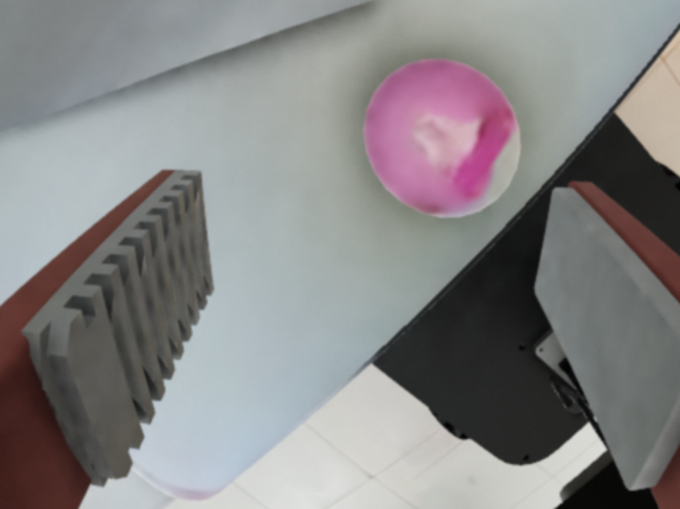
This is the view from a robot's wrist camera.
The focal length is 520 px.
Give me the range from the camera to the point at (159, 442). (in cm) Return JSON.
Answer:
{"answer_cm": 22.2}
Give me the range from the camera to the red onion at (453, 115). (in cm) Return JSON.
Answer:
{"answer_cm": 13.4}
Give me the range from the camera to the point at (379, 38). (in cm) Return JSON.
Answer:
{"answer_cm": 16.8}
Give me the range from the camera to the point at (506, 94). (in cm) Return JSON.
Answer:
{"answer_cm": 17.1}
